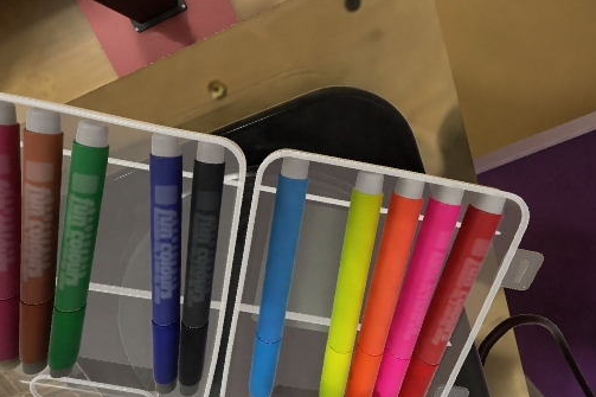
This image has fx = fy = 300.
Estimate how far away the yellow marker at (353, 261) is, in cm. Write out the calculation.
True span ≈ 1.1 cm
Edges: (341, 259), (369, 264)
Span in pixels = sqrt((369 - 341)^2 + (264 - 259)^2) = 28 px
Depth = focal length * true span / span in pixels = 300 * 1.1 / 28 = 11.8 cm
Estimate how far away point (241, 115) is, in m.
0.17
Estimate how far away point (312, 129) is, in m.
0.13
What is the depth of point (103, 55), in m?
1.07
